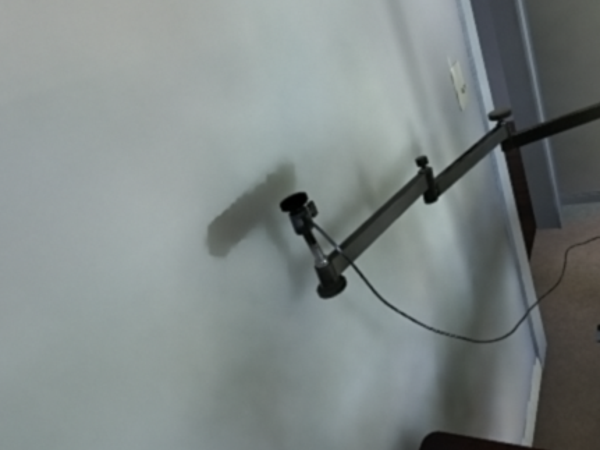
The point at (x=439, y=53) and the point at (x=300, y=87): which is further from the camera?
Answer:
the point at (x=439, y=53)
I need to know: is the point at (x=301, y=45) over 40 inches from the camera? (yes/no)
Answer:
no
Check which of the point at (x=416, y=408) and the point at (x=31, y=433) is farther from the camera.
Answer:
the point at (x=416, y=408)
